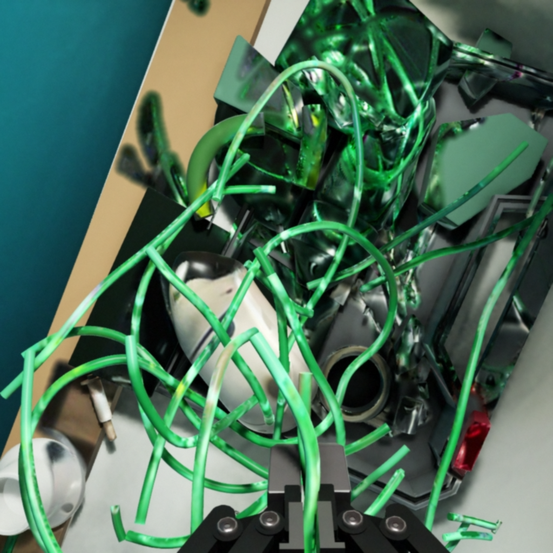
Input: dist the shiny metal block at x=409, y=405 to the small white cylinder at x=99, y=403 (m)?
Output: 0.211 m
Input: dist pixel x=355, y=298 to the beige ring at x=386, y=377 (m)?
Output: 0.063 m
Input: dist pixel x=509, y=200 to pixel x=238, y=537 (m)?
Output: 0.327 m
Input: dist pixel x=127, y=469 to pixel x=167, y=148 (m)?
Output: 0.233 m
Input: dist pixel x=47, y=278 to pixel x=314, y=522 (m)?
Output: 0.404 m
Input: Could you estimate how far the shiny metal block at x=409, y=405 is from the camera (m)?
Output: 0.425 m
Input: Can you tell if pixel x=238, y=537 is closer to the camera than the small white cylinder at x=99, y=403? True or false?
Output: True
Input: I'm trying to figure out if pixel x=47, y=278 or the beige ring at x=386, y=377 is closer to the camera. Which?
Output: The beige ring at x=386, y=377
